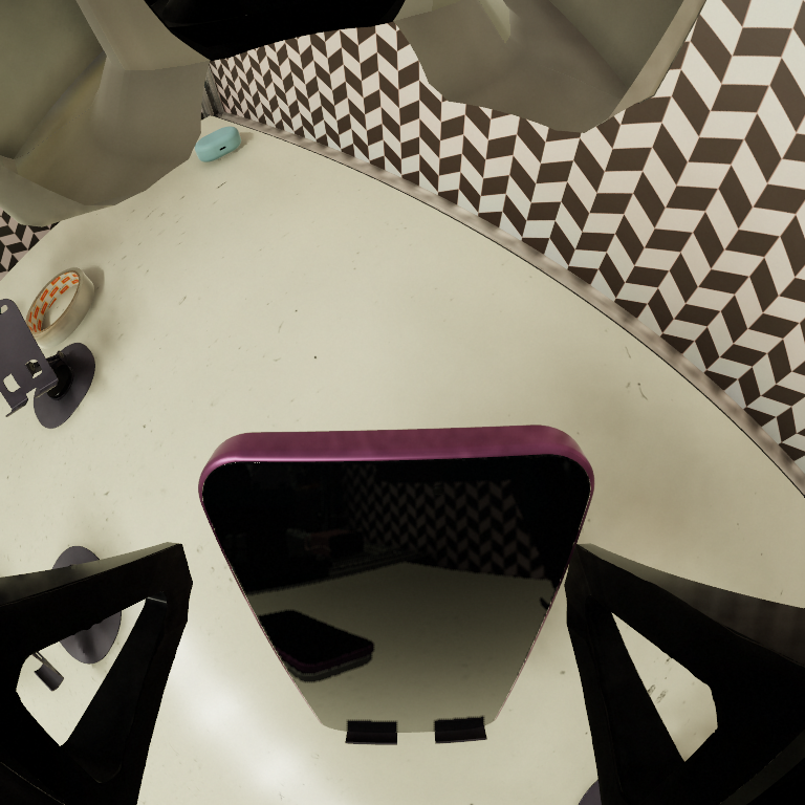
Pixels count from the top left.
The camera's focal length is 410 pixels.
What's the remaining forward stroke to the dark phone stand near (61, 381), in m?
0.191m forward.
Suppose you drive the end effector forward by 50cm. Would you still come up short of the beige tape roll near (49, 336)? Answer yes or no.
no
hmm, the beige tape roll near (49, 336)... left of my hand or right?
I'm going with left.
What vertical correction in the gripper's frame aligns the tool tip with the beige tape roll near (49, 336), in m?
Move 0.051m up.
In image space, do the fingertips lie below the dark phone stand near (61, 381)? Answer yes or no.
Yes.
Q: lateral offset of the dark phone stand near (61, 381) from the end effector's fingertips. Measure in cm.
It comes to 29.5cm to the left.
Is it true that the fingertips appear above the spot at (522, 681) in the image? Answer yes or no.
Yes.
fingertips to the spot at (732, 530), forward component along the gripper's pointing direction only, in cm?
9.9cm or so.
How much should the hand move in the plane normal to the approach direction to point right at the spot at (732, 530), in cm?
The gripper should go 23.3cm to the right and 7.4cm down.
